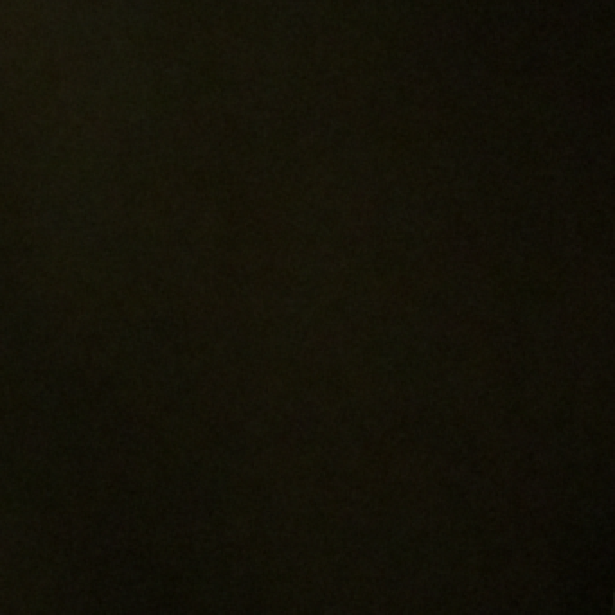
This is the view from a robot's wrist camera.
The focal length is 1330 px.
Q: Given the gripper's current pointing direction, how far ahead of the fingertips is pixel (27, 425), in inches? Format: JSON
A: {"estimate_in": 2.8}
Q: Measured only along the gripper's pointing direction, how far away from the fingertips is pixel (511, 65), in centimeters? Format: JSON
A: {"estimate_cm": 2.3}
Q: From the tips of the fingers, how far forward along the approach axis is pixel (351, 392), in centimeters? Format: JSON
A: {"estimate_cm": 3.7}
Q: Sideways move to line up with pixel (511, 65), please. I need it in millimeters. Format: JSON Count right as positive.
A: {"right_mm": 40}
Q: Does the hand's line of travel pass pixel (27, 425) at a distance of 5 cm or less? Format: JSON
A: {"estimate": true}
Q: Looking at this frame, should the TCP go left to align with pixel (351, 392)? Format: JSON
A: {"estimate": false}
